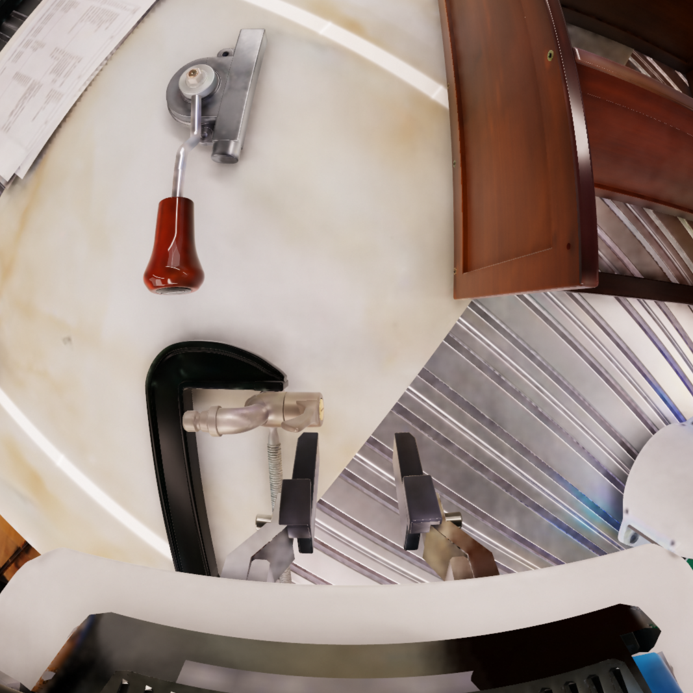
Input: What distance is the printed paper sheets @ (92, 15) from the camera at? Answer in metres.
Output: 0.308 m
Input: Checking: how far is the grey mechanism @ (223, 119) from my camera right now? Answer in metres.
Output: 0.313 m
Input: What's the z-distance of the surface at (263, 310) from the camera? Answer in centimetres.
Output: 35.0 cm
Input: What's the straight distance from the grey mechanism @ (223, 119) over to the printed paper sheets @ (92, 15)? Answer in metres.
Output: 0.296 m
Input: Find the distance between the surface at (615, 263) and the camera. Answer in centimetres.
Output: 36.2 cm
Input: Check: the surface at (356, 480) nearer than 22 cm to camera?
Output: nope
